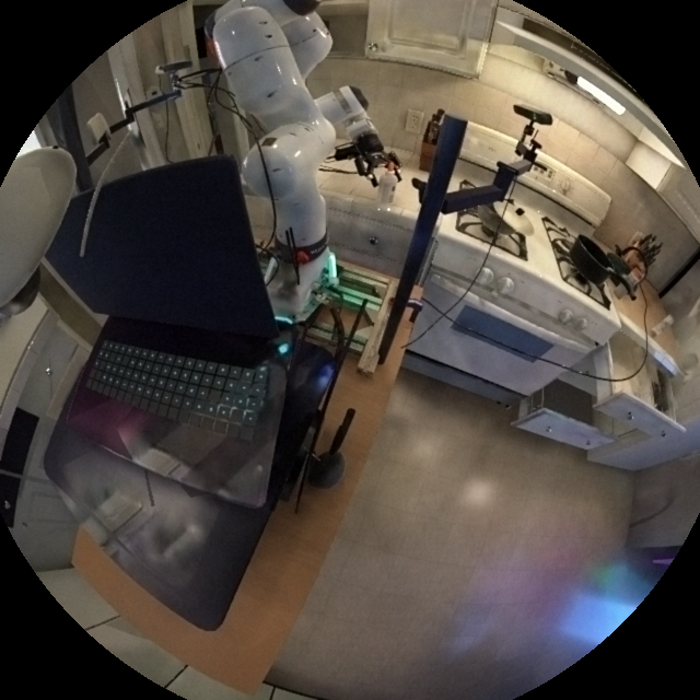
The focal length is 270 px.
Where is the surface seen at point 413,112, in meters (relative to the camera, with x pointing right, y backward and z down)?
(0.283, -0.818, -1.051)

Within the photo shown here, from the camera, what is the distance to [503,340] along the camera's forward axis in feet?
2.998

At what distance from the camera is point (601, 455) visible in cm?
103.2

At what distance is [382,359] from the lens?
589mm

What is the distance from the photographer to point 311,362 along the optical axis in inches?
15.44

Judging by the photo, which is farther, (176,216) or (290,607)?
(290,607)

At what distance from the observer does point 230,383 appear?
1.061ft

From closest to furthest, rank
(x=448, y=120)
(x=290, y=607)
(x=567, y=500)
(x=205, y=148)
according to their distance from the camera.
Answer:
(x=448, y=120) → (x=290, y=607) → (x=567, y=500) → (x=205, y=148)

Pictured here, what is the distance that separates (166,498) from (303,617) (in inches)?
49.11

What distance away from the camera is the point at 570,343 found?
0.726 meters

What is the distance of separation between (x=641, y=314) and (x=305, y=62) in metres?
1.487

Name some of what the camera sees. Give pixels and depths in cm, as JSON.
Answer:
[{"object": "burner grate", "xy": [567, 278], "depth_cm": 64.9}, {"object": "white glue bottle", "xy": [384, 187], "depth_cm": 67.1}, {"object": "open white drawer", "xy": [613, 404], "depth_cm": 59.0}, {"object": "laptop", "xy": [207, 415], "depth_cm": 30.2}]

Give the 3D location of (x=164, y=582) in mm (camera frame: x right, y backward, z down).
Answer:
(-266, -208, 334)

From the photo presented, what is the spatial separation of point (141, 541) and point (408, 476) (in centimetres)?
120.7

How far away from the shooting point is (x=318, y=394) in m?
0.370

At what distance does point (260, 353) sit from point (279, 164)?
0.880 ft

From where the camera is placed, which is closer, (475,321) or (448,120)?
(448,120)

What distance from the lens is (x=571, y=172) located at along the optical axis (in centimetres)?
65.9
